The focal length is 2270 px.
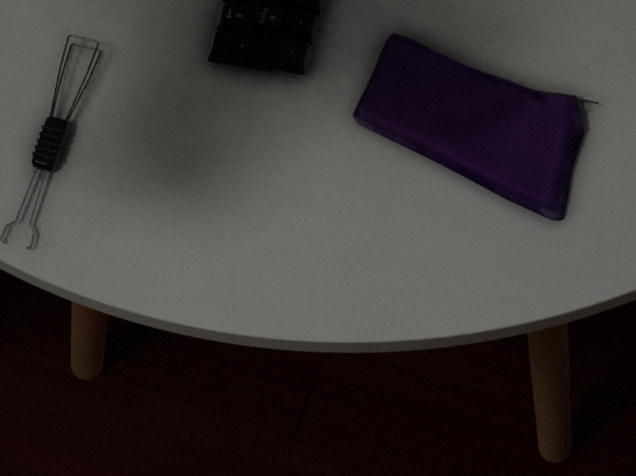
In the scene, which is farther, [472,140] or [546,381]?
[546,381]

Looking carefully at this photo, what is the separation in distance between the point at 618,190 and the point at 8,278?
0.90m

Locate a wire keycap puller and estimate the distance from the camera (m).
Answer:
[56,131], 1.228 m

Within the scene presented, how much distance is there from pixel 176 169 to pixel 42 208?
75 mm

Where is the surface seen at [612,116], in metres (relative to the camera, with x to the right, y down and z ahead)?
(0.160, -0.066, 1.234)

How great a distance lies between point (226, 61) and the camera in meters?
1.25

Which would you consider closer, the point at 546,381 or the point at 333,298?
the point at 333,298

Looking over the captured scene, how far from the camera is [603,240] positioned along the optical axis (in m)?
1.21

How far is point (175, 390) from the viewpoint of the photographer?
196.5 centimetres

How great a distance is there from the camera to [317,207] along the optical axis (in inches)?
47.99

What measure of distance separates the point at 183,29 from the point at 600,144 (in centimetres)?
23.9

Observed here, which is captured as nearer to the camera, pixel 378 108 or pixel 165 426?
pixel 378 108

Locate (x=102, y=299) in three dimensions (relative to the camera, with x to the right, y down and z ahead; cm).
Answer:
(-11.4, 3.2, 120.3)

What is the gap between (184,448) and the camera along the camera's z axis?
194.6cm

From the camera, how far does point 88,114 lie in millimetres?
1243

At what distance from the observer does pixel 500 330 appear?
1.20 m

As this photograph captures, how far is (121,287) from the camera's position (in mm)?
1205

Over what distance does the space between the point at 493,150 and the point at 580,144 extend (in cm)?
4.9
